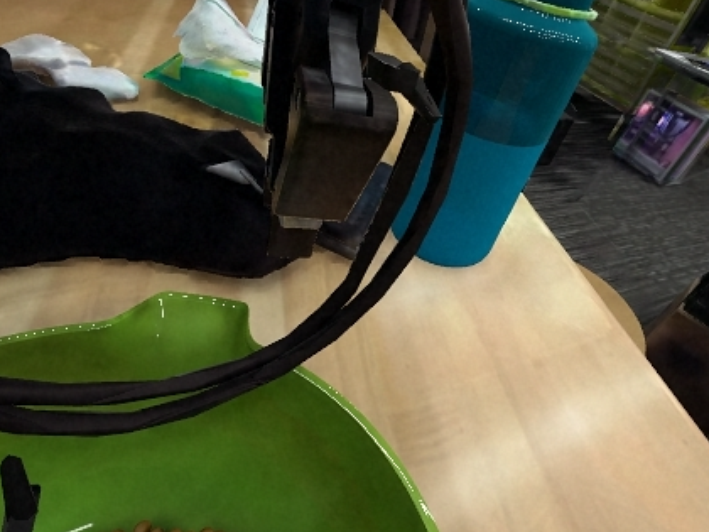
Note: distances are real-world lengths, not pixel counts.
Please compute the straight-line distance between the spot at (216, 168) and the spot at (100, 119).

113 mm

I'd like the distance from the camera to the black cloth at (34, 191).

281 mm

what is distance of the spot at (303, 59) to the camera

130 mm

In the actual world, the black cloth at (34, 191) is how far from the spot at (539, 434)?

344 mm

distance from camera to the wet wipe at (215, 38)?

401 mm

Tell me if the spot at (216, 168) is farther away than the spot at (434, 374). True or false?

true

